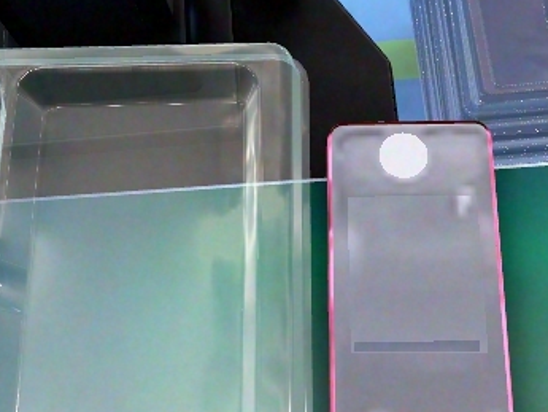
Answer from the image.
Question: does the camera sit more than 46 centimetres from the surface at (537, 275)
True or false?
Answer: false

